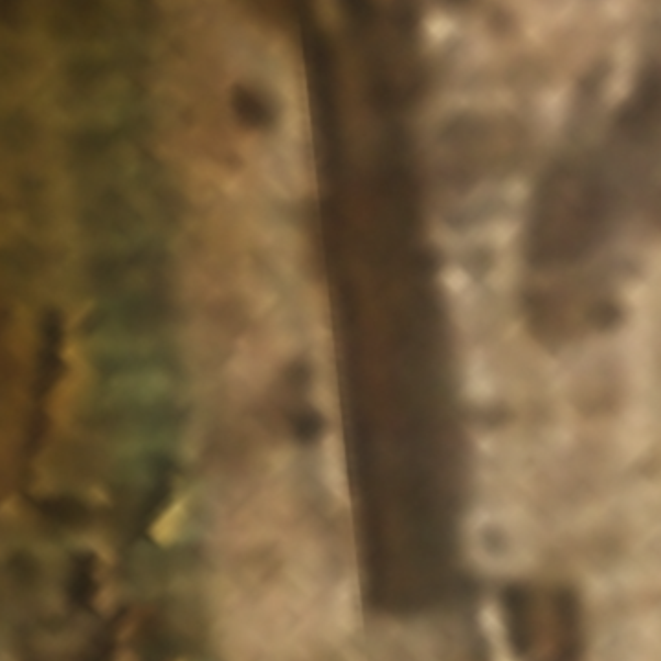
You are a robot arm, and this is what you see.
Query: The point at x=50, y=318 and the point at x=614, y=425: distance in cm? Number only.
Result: 6.4
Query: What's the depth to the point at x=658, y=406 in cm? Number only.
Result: 18.2
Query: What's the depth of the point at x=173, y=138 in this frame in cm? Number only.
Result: 17.4
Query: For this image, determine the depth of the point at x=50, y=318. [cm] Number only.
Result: 17.7
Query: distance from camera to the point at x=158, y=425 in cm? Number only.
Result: 18.0
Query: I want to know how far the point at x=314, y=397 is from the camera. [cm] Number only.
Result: 18.0
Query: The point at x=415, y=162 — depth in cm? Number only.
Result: 17.7
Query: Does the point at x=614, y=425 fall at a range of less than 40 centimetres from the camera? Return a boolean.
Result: True
